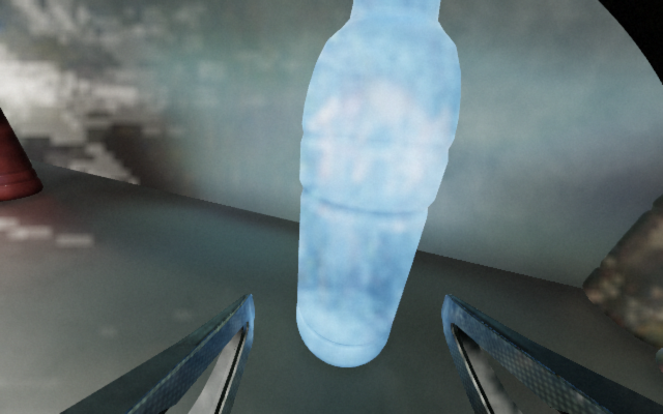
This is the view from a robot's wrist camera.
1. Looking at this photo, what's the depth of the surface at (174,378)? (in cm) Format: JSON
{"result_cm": 5.0}
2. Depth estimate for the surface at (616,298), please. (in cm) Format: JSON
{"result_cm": 19.6}
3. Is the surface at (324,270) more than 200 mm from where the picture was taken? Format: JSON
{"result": false}
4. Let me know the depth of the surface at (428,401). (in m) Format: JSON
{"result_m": 0.130}
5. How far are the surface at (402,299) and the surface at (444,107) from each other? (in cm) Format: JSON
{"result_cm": 19.2}
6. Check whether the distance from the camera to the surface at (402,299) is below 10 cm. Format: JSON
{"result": false}
